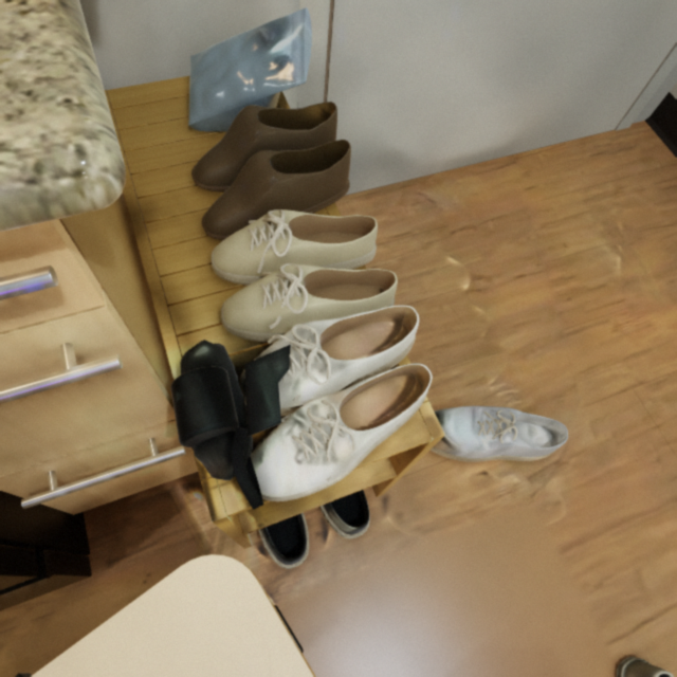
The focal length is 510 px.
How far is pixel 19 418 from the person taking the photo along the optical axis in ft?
1.63

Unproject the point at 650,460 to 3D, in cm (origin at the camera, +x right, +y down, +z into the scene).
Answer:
(66.2, 26.0, 109.4)

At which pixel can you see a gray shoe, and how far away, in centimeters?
(501, 437), 99.3 centimeters

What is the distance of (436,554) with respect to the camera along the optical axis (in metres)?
0.98

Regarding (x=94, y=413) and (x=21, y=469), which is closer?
(x=94, y=413)

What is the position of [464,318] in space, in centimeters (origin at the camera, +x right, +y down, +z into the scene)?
(29.6, -4.6, 120.7)

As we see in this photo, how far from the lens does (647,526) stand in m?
1.03

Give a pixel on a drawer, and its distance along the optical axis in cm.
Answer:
(108,482), 77.7 cm

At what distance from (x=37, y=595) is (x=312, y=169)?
80.8cm

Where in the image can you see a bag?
(249, 74)

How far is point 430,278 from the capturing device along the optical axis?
124.7 centimetres

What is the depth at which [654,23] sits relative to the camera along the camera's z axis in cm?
119.2

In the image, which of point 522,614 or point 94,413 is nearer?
point 94,413

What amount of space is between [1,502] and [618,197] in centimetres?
154.0

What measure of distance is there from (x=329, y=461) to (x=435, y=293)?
772 millimetres

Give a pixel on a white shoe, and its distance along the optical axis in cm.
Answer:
(311,462), 53.8 cm

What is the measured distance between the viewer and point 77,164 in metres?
0.24

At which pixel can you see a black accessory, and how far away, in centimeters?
[226, 456], 52.4 centimeters

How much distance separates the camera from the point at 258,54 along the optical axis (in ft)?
2.35

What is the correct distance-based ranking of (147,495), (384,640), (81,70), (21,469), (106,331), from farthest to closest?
(147,495) → (384,640) → (21,469) → (106,331) → (81,70)

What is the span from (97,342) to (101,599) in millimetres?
685

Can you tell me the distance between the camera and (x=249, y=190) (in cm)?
67.4
